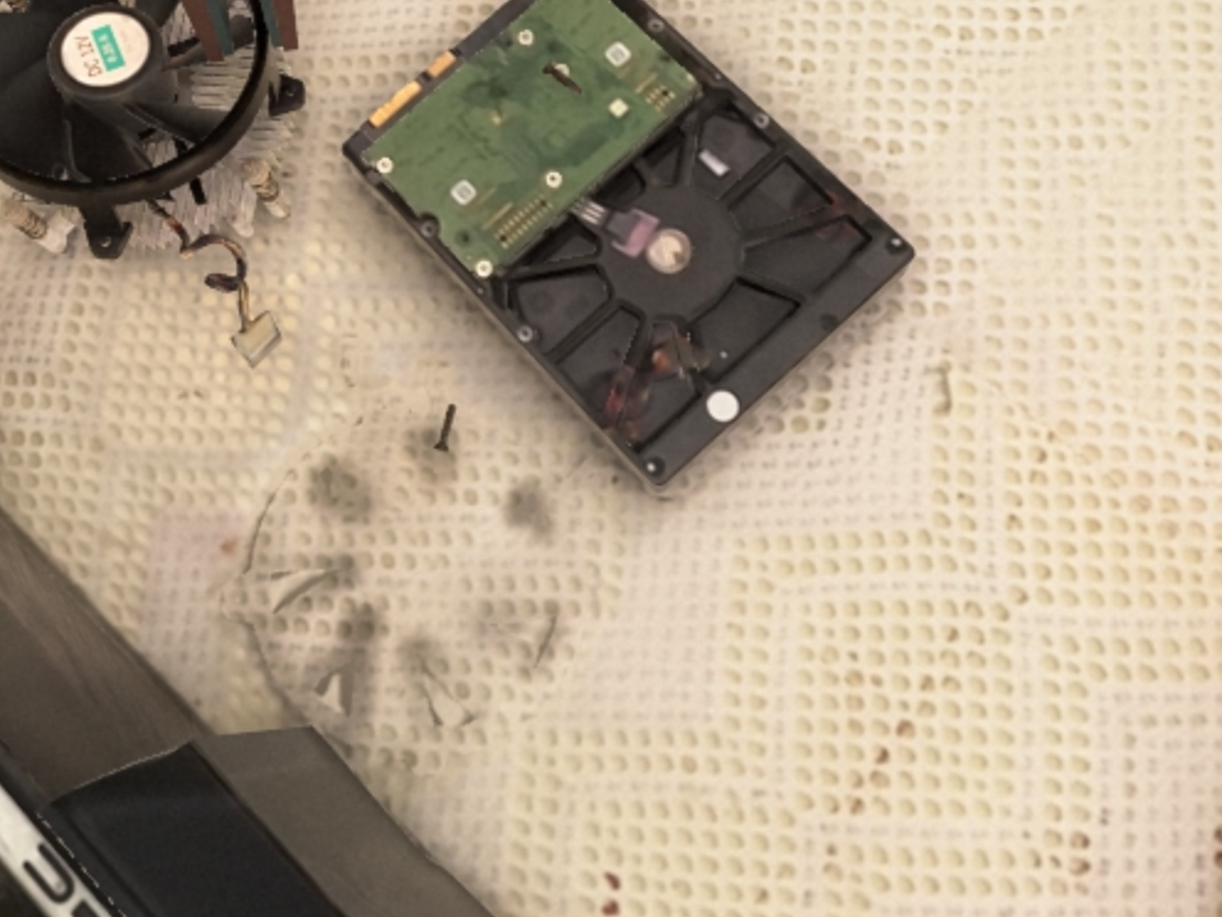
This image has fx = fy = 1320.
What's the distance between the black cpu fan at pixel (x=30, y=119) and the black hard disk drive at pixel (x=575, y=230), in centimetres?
16.3

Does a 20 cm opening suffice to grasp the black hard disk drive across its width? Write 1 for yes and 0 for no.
1

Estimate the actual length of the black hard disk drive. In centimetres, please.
14.4

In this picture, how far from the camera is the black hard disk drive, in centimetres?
39.5

